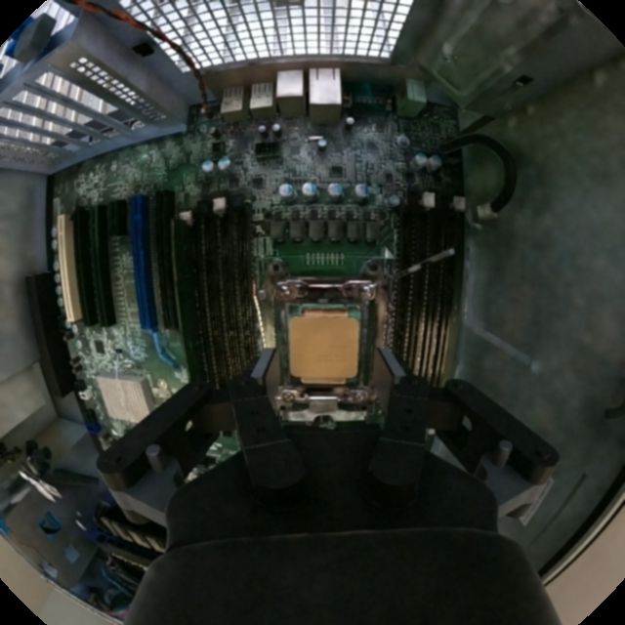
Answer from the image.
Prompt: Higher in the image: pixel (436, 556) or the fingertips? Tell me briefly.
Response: In the image, the fingertips appear higher than pixel (436, 556).

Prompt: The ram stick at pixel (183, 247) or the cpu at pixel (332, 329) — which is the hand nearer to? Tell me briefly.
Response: Looks like the cpu.

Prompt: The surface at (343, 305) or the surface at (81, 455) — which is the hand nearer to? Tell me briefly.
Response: Looks like the surface at (343, 305).

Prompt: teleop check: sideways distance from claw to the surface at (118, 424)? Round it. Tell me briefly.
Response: Roughly 19 cm to the left for the surface at (118, 424).

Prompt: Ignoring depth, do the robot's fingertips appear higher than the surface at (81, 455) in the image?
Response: Yes.

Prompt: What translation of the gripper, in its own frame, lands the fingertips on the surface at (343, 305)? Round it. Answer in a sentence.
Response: The TCP reaches the surface at (343, 305) after a tool-frame translation of 1 cm to the right, 3 cm up and 3 cm forward.

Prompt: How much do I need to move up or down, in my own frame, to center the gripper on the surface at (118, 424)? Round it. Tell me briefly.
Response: Should be 9 cm down.

